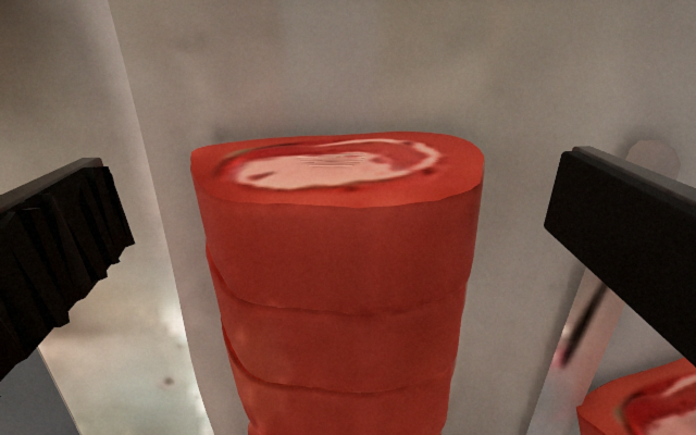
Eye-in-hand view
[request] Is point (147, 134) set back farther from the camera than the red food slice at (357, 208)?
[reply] Yep.
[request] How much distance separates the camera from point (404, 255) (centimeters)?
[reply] 8.8
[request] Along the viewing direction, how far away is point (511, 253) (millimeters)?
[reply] 174
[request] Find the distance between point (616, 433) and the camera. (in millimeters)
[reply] 189
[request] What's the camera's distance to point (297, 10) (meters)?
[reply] 0.126
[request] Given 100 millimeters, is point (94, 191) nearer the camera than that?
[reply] Yep.
